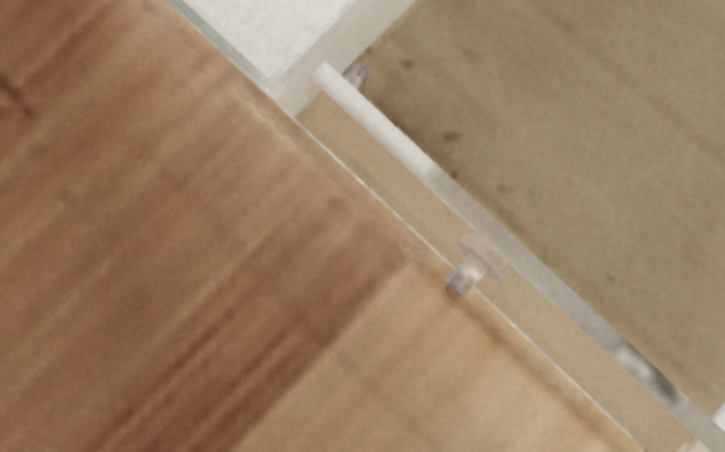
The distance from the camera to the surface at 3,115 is 17.1 cm.
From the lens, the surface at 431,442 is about 16.8 cm away.
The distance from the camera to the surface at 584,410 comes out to 17.0 cm.
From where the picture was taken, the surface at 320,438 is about 16.8 cm away.
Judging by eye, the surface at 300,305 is 17.0 cm from the camera.
